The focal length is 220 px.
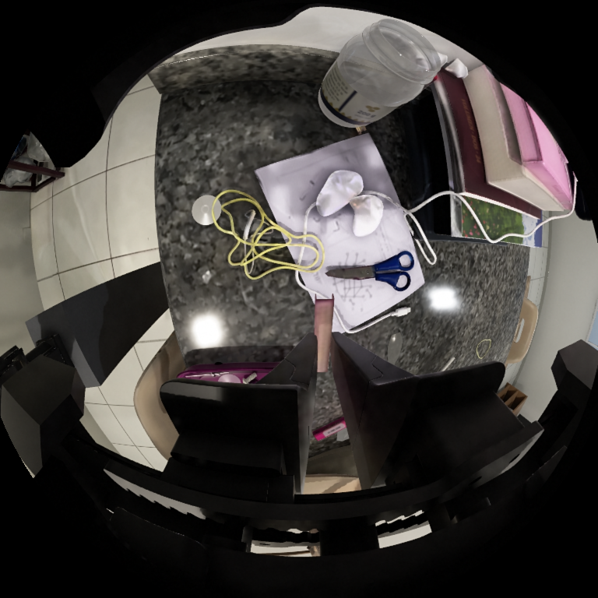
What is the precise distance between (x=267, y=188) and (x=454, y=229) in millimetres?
208

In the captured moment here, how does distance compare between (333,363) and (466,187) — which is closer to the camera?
(333,363)

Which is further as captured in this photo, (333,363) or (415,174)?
(415,174)

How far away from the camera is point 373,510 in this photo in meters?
0.02

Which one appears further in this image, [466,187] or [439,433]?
[466,187]

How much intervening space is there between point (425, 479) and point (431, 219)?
0.28 m

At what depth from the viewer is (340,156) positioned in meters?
0.21

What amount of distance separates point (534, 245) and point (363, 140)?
13.42 inches

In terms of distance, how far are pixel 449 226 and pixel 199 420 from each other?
0.928ft

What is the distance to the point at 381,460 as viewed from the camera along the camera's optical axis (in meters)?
0.04

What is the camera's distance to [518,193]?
146mm

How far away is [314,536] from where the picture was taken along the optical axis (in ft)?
0.10

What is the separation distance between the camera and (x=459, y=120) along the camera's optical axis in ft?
0.42

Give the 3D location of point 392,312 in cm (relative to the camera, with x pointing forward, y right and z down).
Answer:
(28.2, 12.6, 1.9)

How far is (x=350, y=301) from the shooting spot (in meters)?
0.27

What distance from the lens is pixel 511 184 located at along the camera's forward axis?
12.8 cm

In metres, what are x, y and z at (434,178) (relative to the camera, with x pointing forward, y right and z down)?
(0.210, 0.169, -0.149)
